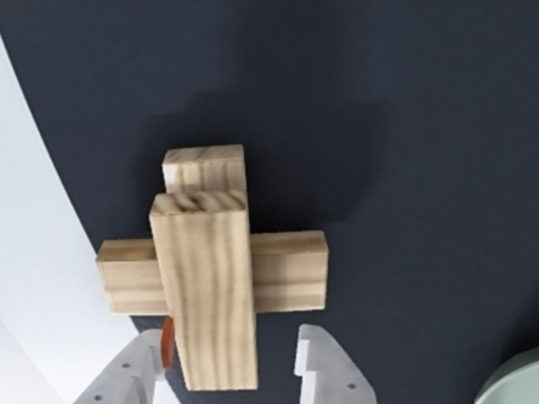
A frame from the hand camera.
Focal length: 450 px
Any idea how wide the wooden block seen at (222, 312) is (centimeters)? 2 cm or so.
Report the depth value at the wooden block seen at (222, 312). Use centimeters. Its depth is about 11 cm.
